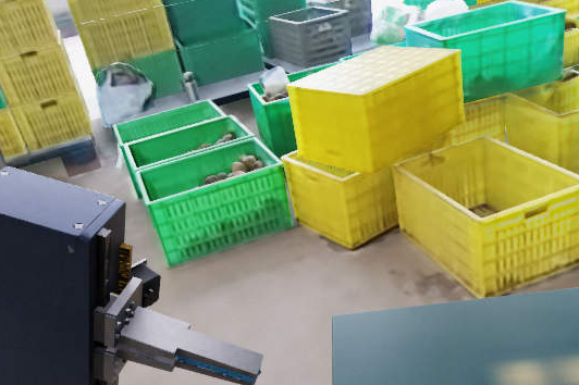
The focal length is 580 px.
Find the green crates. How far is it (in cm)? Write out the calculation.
Position in the image: (175, 207)
Endpoints: (152, 219), (283, 175)
Apparent span = √((283 − 152)² + (219 − 175)²) = 138 px
Actual span ≈ 47.2 cm
Distance from the camera = focal length × actual span ÷ apparent span = 580 × 47.2 ÷ 138 = 198.4 cm
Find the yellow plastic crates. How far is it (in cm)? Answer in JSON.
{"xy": [497, 230], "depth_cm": 148.2}
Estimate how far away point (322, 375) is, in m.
1.432
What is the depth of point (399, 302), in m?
1.632
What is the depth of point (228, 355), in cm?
35.1
